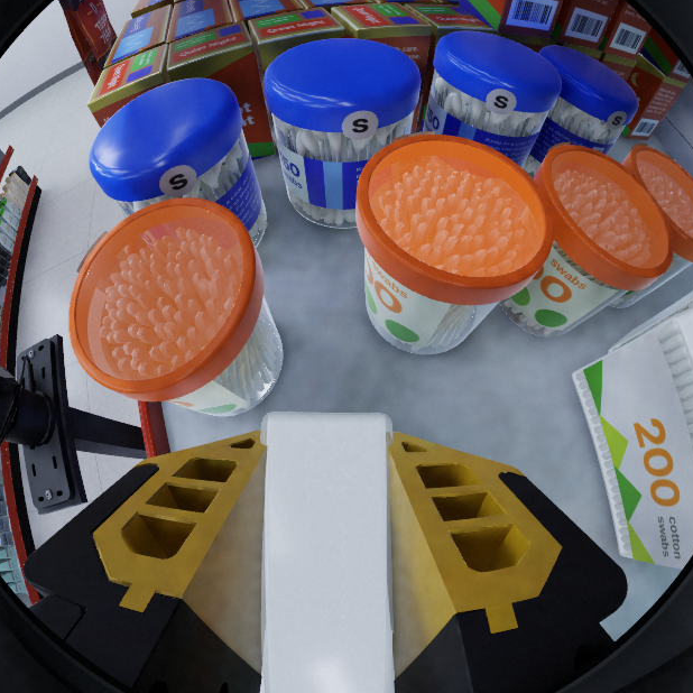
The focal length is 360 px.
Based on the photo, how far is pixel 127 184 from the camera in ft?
0.357

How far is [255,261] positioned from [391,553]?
0.084m

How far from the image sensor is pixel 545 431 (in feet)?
0.519

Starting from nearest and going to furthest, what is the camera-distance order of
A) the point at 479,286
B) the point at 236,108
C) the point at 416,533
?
the point at 416,533 → the point at 479,286 → the point at 236,108

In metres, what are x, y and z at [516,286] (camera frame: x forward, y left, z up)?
(0.099, -0.050, 0.018)

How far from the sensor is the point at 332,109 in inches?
4.60

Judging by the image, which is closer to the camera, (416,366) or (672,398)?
(672,398)

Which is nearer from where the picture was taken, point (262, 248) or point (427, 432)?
point (427, 432)

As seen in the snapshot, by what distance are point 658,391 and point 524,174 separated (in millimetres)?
99

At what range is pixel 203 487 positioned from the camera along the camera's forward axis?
5.9cm

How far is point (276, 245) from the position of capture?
0.634 ft

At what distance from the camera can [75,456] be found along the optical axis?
0.318 metres

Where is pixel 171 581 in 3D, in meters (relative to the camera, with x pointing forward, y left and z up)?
(0.035, 0.022, -0.029)

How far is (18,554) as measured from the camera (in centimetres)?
86.4

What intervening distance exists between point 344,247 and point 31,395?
372 millimetres

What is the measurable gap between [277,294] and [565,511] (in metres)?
0.185

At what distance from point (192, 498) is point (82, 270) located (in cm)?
9.0

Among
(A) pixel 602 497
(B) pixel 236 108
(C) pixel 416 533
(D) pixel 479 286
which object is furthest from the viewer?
(A) pixel 602 497

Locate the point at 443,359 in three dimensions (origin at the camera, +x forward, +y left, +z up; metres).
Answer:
(0.171, -0.047, -0.006)

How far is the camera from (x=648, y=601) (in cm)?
12.1

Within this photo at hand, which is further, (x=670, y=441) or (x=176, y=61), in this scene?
(x=176, y=61)

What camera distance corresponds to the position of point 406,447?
8.4 cm

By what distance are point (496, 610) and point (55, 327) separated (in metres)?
1.919
